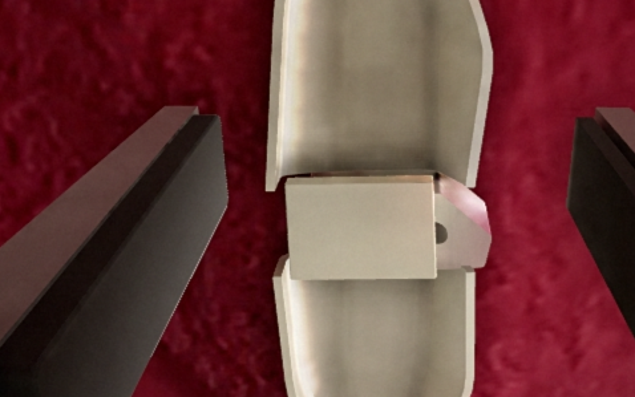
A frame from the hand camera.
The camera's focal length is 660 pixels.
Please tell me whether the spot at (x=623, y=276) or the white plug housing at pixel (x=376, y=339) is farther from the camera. The white plug housing at pixel (x=376, y=339).
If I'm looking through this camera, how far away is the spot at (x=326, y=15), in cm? 9.4 cm.
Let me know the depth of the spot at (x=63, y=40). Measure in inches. 4.2 in.
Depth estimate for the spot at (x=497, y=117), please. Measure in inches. 4.1 in.
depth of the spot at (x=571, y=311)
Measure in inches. 4.7 in.
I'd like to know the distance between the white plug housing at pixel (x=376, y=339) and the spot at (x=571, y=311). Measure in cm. 3.6 cm.
